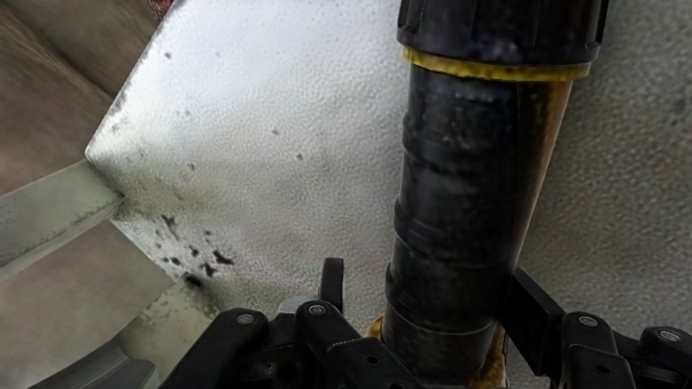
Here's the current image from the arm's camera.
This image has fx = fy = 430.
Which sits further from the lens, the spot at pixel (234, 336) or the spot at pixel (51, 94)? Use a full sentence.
Out of the spot at pixel (51, 94) and the spot at pixel (234, 336), the one further from the camera is the spot at pixel (51, 94).

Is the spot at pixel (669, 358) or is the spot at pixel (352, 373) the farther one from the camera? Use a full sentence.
Depth comparison of the spot at pixel (669, 358) and the spot at pixel (352, 373): the farther is the spot at pixel (669, 358).

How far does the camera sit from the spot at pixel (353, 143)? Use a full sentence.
From the viewpoint of this photo, the spot at pixel (353, 143) is 18.8 centimetres away.

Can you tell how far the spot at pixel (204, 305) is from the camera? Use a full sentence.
Measured from the camera, the spot at pixel (204, 305) is 26.6 centimetres away.

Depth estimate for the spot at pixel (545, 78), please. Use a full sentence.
The spot at pixel (545, 78) is at a depth of 10.6 centimetres.

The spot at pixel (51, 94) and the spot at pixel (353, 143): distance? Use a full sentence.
The estimated distance from the spot at pixel (353, 143) to the spot at pixel (51, 94) is 30.1 centimetres.

